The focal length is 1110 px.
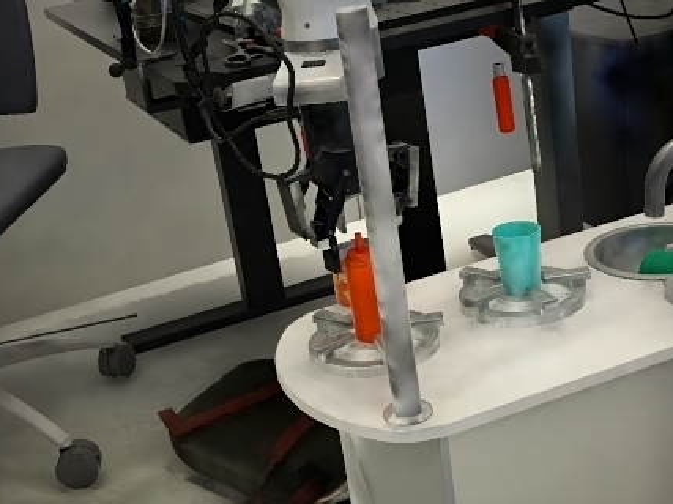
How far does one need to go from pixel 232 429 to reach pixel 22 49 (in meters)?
0.759

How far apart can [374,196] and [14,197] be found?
1018 mm

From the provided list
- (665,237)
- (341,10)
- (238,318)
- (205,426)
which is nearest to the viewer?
(341,10)

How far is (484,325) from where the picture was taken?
3.671ft

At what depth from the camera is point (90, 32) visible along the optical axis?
168.5cm

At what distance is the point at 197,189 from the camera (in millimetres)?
2606

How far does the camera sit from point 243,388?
1882mm

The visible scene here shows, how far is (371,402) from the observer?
1.004 m

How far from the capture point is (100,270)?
8.378 feet

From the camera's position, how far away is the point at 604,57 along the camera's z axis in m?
2.308

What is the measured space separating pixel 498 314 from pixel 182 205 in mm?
1587

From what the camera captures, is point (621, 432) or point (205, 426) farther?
point (205, 426)

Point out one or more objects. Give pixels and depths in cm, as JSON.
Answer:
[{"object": "teal cup", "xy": [519, 251], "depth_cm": 111.8}]

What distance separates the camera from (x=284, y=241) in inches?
108.01

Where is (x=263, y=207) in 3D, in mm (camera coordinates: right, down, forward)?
(-147, -91, 2253)

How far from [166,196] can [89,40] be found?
0.918 metres

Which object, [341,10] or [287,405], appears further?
[287,405]

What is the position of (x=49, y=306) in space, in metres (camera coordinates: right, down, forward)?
(-0.650, 0.123, 2.524)
